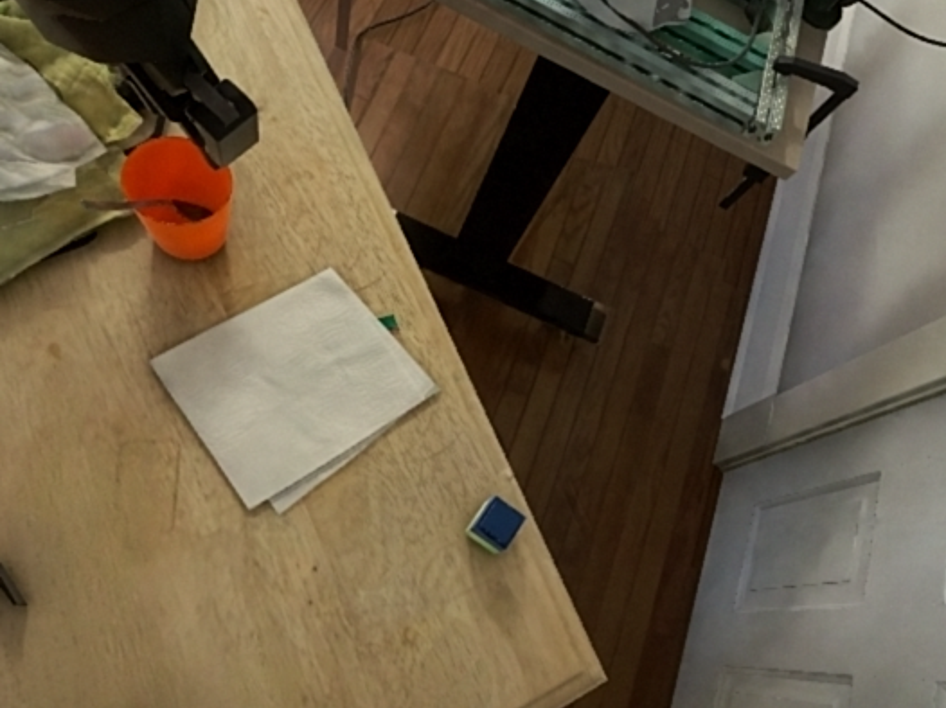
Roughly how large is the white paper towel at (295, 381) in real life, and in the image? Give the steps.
Real span ≈ 18.7 cm
Endpoints: (205, 443), (393, 315)
Apparent span = √((393 − 205)² + (443 − 315)²) = 227 px
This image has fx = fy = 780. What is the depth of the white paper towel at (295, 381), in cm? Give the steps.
Depth = focal length × real span ÷ apparent span = 780 × 18.7 ÷ 227 = 64.3 cm
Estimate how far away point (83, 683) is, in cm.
54.7
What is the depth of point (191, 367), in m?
0.631
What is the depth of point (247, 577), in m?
0.601
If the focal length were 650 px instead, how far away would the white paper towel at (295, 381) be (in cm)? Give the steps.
Depth = focal length × real span ÷ apparent span = 650 × 18.7 ÷ 227 = 53.5 cm
